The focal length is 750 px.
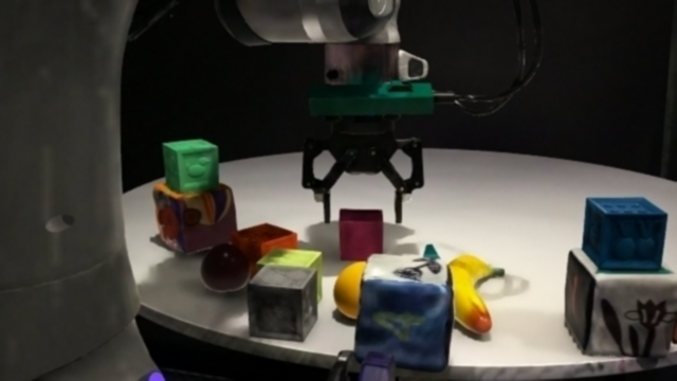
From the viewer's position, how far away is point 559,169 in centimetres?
141.8

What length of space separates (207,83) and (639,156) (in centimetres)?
103.7

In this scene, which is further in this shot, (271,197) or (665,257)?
(271,197)

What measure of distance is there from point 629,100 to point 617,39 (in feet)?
0.434

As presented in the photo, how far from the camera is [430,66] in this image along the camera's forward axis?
1.717m

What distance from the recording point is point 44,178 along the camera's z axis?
10.99 inches

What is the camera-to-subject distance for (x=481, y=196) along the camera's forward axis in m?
1.225

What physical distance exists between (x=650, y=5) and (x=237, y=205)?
0.985 meters

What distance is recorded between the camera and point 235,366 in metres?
2.073

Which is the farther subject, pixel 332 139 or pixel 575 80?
pixel 575 80

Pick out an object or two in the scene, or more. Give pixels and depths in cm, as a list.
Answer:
- multicolored cube (188, 222): 91.9 cm
- blue block (620, 222): 65.7 cm
- yellow banana (461, 270): 78.9 cm
- gray block (282, 294): 69.5 cm
- magenta block (368, 231): 90.7 cm
- black-and-white cube (611, 323): 66.3 cm

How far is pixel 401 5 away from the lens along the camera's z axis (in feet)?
5.584

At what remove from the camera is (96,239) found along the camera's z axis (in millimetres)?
305

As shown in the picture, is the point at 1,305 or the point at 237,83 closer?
the point at 1,305

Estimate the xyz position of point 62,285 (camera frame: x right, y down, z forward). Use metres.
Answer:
(-0.108, 0.037, 0.292)

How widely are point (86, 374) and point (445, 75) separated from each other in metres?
1.492

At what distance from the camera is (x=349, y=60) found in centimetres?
83.8

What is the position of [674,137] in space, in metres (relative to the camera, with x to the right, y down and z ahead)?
(0.730, -0.116, 1.627)
